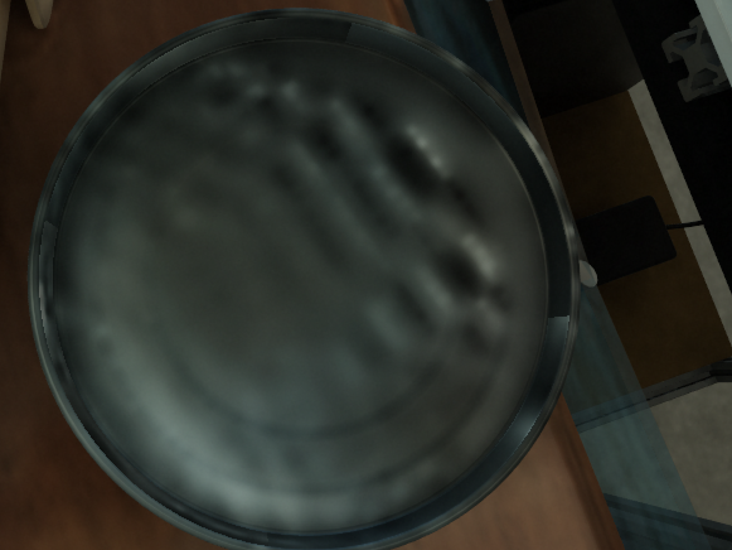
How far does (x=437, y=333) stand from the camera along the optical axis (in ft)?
0.303

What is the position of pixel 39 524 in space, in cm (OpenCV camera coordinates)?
(-6.6, 5.1, 14.8)

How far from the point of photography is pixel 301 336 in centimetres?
8.9

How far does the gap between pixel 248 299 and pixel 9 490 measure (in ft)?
0.308

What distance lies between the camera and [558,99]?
2.208ft

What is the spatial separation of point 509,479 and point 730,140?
0.421 ft

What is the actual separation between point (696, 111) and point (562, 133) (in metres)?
0.530

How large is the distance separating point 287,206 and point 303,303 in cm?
1.2

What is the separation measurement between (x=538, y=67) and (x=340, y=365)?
48.8cm

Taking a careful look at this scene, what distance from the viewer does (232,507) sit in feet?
0.275

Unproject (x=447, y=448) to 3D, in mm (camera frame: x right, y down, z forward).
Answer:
(9, 20, 90)

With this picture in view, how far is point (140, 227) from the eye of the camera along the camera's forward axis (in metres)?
0.086

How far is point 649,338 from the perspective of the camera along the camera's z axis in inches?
29.11

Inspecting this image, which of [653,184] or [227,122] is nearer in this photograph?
[227,122]

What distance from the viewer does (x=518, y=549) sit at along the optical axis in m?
0.171

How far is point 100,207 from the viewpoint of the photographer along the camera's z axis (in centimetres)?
8.5

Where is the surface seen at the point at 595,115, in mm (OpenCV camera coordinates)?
(214, -152, 761)

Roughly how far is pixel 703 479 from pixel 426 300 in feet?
3.033

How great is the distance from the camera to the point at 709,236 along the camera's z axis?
240mm
